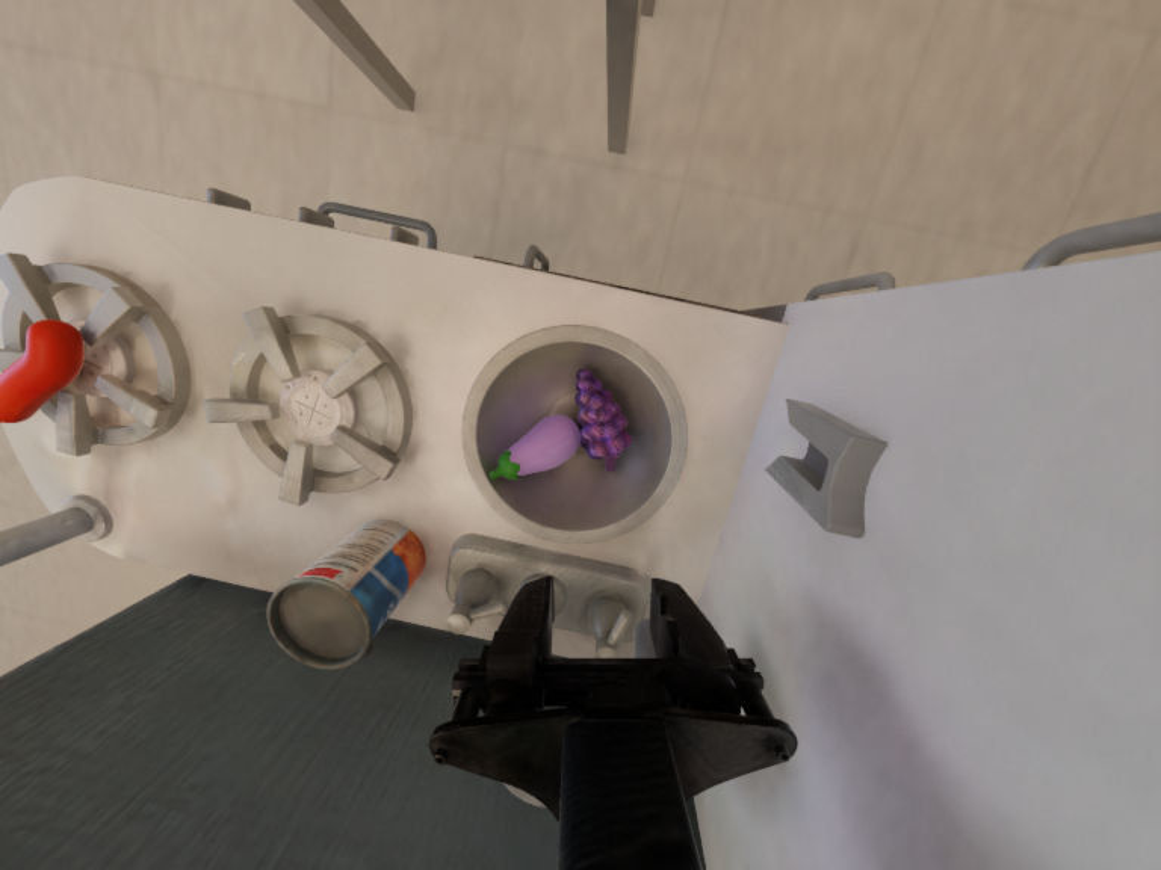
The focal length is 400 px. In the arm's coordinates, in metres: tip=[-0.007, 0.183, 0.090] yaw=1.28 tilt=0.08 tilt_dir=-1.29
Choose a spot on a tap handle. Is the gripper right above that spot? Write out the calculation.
Tap handle: at (470, 583)
Going straight down, the gripper lands at: (605, 467)
Error right in the picture: about -0.095 m
Error up in the picture: about -0.061 m
Picture right, in the arm's axes = (cos(yaw), sin(yaw)) = (cos(1.28), sin(1.28)) = (0.287, 0.958)
Picture up, in the arm's axes = (-sin(yaw), cos(yaw)) = (-0.958, 0.287)
Move = error right * picture right + error up * picture up = -0.095 * (0.287, 0.958) + (-0.061) * (-0.958, 0.287) = (0.031, -0.109) m
New position = tip + move = (-0.007, 0.183) + (0.031, -0.109) = (0.024, 0.074) m
Distance to move = sqrt(0.031^2 + (-0.109)^2) = 0.113 m
Lined up (within 0.02 m)? 0.113 >= 0.02, so no
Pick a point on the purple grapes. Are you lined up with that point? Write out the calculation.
Purple grapes: at (603, 426)
Going straight down, the gripper lands at: (605, 467)
Error right in the picture: about -0.002 m
Error up in the picture: about 0.043 m
Picture right, in the arm's axes = (cos(yaw), sin(yaw)) = (cos(1.28), sin(1.28)) = (0.287, 0.958)
Picture up, in the arm's axes = (-sin(yaw), cos(yaw)) = (-0.958, 0.287)
Move = error right * picture right + error up * picture up = -0.002 * (0.287, 0.958) + 0.043 * (-0.958, 0.287) = (-0.042, 0.010) m
New position = tip + move = (-0.007, 0.183) + (-0.042, 0.010) = (-0.049, 0.193) m
Distance to move = sqrt((-0.042)^2 + 0.010^2) = 0.043 m
Lined up (within 0.02 m)? 0.043 >= 0.02, so no
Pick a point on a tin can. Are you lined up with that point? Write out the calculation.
Tin can: at (339, 604)
Going straight down, the gripper lands at: (605, 467)
Error right in the picture: about -0.164 m
Error up in the picture: about -0.051 m
Picture right, in the arm's axes = (cos(yaw), sin(yaw)) = (cos(1.28), sin(1.28)) = (0.287, 0.958)
Picture up, in the arm's axes = (-sin(yaw), cos(yaw)) = (-0.958, 0.287)
Move = error right * picture right + error up * picture up = -0.164 * (0.287, 0.958) + (-0.051) * (-0.958, 0.287) = (0.002, -0.172) m
New position = tip + move = (-0.007, 0.183) + (0.002, -0.172) = (-0.005, 0.011) m
Distance to move = sqrt(0.002^2 + (-0.172)^2) = 0.172 m
Lined up (within 0.02 m)? 0.172 >= 0.02, so no
